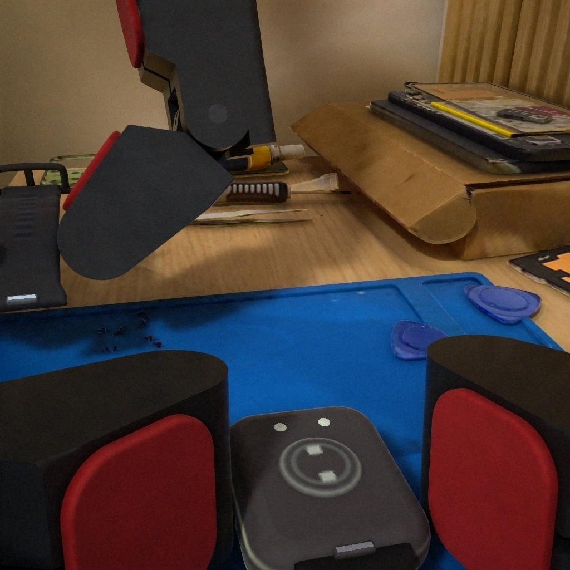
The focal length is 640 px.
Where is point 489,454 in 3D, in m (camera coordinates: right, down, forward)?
(0.035, 0.029, 0.111)

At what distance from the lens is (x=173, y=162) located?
0.645 ft

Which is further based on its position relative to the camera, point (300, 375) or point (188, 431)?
point (300, 375)

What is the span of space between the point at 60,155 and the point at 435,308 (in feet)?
1.328

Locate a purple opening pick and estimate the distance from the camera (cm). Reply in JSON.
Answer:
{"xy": [490, 296], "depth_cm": 25.5}

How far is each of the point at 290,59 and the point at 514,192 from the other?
31.2cm

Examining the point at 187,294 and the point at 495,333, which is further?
the point at 187,294

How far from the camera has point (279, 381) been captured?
21.0 cm

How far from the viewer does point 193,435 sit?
0.109 m

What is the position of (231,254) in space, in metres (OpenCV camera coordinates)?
(-0.025, -0.015, 0.306)

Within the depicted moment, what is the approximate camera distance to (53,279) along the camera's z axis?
0.190m

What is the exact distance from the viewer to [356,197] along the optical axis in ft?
1.249

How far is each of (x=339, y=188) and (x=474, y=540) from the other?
0.298 meters

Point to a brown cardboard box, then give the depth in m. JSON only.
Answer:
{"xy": [475, 195], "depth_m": 0.284}

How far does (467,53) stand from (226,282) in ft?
1.148

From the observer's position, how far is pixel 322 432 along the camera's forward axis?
14.9cm

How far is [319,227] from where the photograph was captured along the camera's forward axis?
337 millimetres

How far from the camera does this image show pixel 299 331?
238 millimetres

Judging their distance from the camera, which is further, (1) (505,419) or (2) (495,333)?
(2) (495,333)
